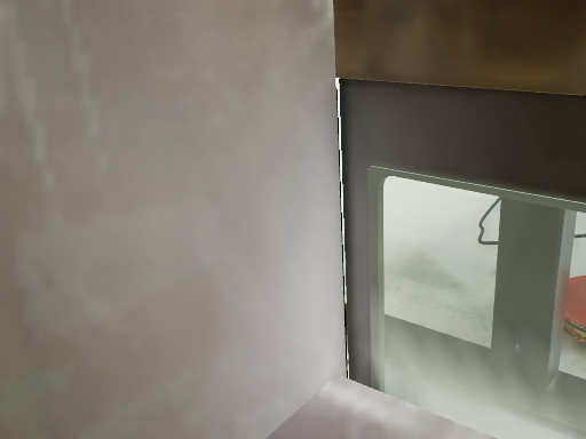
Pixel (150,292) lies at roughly 34.5 cm from the camera.
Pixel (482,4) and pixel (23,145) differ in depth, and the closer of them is pixel (23,145).
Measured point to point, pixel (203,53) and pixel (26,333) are 16.7 cm apart.
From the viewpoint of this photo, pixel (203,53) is 34.2 cm away.
